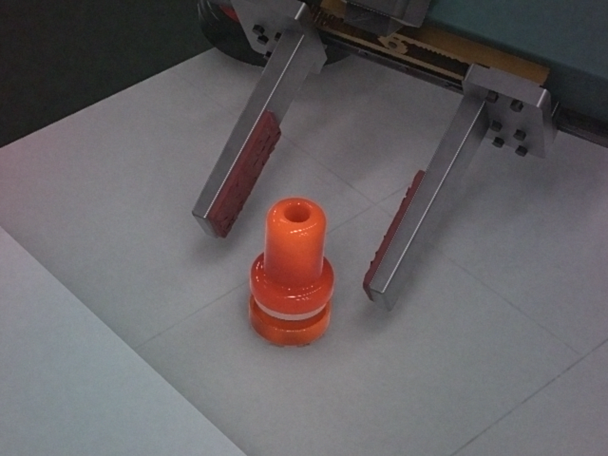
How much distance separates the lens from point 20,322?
438 millimetres

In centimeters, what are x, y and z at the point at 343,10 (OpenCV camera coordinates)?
(1.2, -6.7, 44.4)

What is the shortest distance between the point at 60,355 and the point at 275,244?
0.074 m

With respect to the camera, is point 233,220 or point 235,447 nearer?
point 235,447

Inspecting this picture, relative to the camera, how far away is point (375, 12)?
0.413m

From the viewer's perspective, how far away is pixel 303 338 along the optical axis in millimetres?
438

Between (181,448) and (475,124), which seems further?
(475,124)

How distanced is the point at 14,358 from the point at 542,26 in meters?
0.186

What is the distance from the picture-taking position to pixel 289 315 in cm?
43.2

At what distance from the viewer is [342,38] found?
46.8cm

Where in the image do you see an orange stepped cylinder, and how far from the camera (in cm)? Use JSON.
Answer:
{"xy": [299, 285], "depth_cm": 42.7}

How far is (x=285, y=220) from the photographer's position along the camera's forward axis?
1.365 ft

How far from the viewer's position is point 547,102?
422 mm

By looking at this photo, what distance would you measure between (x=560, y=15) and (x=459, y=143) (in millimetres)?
48

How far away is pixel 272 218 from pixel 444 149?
0.187 feet

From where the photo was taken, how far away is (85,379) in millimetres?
423

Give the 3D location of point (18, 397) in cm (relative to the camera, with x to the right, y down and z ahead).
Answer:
(-8.3, 4.9, 41.6)
